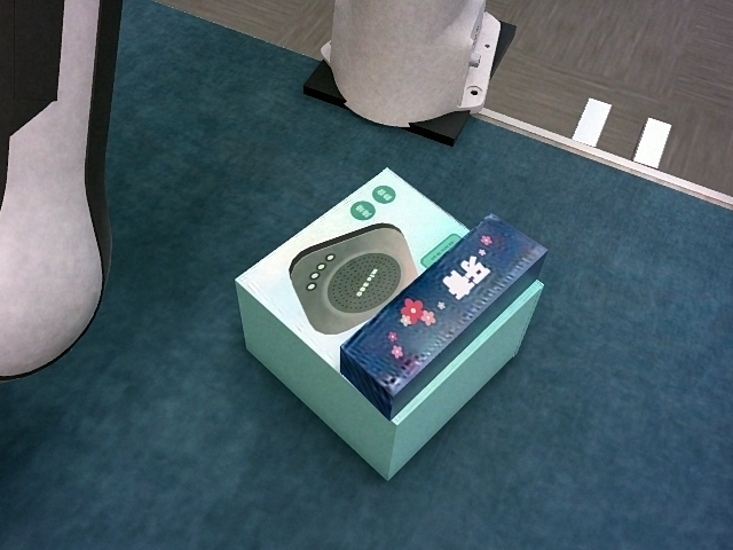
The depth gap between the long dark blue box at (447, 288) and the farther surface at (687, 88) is 145.6 centimetres.
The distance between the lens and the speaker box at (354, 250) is 58.6 centimetres.
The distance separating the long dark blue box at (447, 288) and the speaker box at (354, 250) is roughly 9.1 centimetres.
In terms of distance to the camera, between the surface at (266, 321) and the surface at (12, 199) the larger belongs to the surface at (266, 321).
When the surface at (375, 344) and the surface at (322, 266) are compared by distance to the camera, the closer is the surface at (375, 344).
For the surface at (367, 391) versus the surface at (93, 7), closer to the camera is the surface at (93, 7).
